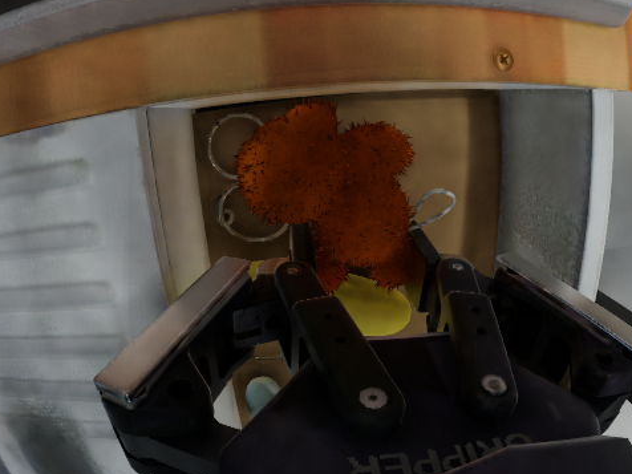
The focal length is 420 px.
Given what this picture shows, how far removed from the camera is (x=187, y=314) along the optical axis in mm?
94

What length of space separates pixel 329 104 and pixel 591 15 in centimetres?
8.9

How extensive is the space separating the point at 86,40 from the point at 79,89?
14mm

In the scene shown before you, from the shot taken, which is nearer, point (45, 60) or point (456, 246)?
point (45, 60)

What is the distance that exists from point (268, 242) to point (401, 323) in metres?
0.08

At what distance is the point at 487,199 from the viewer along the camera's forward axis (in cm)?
20.2

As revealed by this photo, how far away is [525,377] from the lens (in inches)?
3.35

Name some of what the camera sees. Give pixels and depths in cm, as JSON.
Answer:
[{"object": "orange fuzzy toy", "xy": [375, 221], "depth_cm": 13.6}]

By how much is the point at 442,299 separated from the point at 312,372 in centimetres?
4.6

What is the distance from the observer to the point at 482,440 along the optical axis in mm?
69

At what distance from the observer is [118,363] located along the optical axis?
0.08m

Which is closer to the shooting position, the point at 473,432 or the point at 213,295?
the point at 473,432

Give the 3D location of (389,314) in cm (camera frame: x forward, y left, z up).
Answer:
(19.4, -3.5, -3.7)

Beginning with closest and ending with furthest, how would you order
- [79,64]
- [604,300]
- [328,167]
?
[79,64] < [328,167] < [604,300]

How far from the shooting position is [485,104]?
187mm

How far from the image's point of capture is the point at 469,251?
21.3 centimetres

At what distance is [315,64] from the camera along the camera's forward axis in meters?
0.10

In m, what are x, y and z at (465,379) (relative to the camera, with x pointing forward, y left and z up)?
(0.079, -0.031, -0.029)
